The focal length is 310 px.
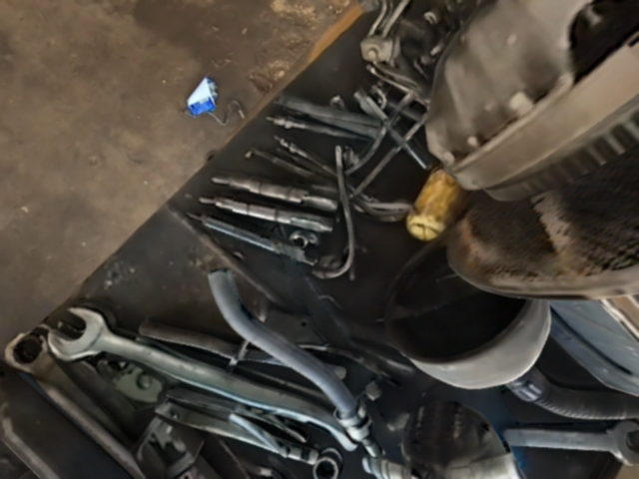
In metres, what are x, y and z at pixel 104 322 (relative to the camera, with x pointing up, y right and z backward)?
(-0.077, -0.199, -0.289)

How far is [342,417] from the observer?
0.272 meters

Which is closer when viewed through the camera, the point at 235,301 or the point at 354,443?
the point at 235,301

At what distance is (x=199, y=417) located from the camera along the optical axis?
0.286 m

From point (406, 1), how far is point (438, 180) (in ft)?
0.636

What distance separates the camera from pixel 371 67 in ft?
1.183

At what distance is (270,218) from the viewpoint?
0.318 meters

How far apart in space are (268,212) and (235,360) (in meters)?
0.144

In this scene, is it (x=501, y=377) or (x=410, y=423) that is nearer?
(x=501, y=377)

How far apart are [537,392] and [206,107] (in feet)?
3.799

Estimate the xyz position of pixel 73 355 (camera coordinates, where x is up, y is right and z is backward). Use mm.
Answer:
(-104, -221, -280)

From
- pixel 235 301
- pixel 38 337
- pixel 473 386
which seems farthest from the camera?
pixel 38 337

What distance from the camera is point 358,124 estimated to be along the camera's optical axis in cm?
35.0

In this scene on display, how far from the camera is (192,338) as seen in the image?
29.4 centimetres

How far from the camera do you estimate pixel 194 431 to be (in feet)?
0.961

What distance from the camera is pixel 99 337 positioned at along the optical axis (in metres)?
0.286

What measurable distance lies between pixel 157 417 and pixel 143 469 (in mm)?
38

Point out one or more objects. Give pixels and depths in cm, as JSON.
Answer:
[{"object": "wide hollow cylinder", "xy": [440, 318], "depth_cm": 33.2}, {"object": "large spanner", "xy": [104, 336], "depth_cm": 28.7}]
